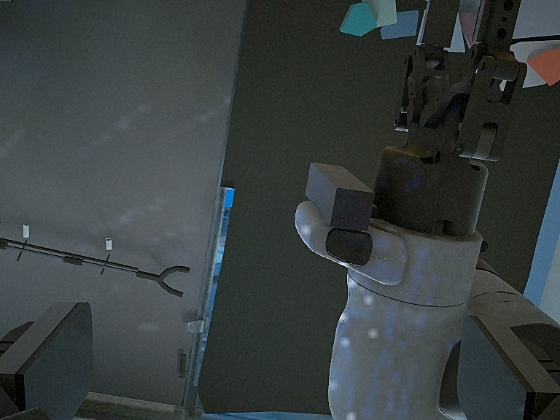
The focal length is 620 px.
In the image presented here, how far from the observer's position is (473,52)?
0.370m

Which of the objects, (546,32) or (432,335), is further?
(546,32)

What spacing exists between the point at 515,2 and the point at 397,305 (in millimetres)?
202

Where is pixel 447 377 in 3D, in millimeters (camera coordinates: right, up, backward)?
(116, -116, -433)

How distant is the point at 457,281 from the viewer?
0.420 m

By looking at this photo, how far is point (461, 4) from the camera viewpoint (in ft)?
5.874

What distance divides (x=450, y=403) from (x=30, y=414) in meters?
0.399

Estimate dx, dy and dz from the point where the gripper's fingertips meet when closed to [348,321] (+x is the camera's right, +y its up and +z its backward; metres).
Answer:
(0.051, -0.051, -0.303)

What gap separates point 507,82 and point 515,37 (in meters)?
1.603

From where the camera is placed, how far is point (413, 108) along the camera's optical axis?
43.7cm

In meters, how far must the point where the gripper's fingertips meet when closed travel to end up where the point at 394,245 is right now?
0.271

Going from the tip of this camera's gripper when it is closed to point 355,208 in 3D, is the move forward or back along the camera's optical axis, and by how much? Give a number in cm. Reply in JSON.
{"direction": "forward", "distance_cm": 24.3}

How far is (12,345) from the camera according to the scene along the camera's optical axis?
0.116 meters

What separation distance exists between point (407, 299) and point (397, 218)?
0.055 metres

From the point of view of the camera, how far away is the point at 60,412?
0.409 ft

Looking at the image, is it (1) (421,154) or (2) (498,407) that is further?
(1) (421,154)

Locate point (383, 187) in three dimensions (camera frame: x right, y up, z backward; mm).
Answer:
(71, 15, -428)

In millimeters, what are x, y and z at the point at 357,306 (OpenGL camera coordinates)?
(55, -69, -444)

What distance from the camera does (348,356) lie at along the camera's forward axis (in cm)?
44.7

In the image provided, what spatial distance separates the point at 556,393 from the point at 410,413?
355 mm

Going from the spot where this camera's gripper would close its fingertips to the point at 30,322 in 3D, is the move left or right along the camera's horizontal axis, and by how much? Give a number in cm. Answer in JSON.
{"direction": "left", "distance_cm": 5.3}

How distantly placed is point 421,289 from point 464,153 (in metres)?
0.098

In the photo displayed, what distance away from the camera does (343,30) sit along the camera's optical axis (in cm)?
169.1

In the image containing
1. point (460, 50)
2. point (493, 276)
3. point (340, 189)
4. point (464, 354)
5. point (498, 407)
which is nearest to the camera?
point (498, 407)

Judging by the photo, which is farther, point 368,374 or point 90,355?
point 368,374

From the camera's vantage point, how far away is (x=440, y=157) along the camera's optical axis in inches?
15.89

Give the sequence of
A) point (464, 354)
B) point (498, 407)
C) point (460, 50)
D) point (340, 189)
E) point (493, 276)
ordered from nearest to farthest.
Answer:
point (498, 407)
point (464, 354)
point (340, 189)
point (493, 276)
point (460, 50)
